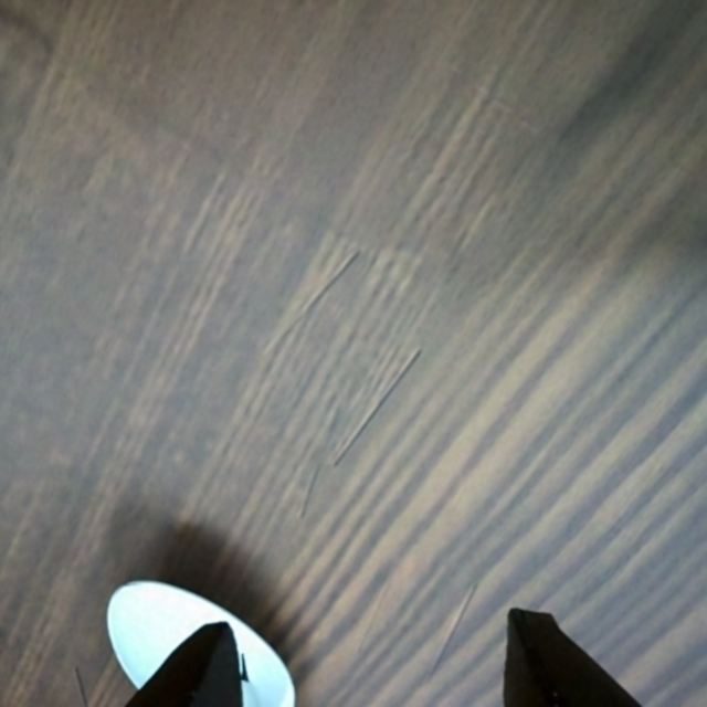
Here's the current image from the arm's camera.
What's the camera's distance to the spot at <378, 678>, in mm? Depth: 211 mm.
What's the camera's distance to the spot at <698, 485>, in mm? Depth: 186 mm.
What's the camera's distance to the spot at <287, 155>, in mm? Depth: 165 mm.
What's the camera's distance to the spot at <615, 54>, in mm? Depth: 155 mm.
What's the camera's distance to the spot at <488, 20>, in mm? Depth: 154 mm.
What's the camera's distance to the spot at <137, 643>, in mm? Depth: 198 mm.
